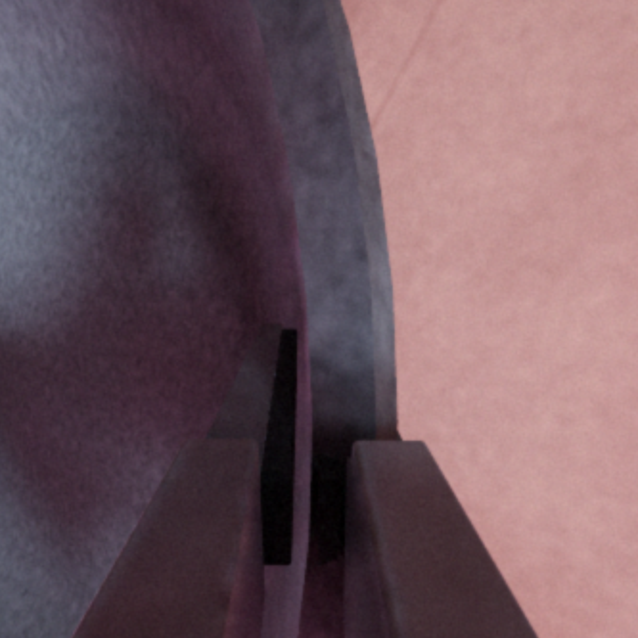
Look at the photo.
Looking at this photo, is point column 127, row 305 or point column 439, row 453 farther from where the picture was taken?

Point column 439, row 453

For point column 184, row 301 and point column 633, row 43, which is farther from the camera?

Point column 633, row 43

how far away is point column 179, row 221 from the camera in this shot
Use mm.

130 millimetres

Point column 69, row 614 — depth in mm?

143 millimetres

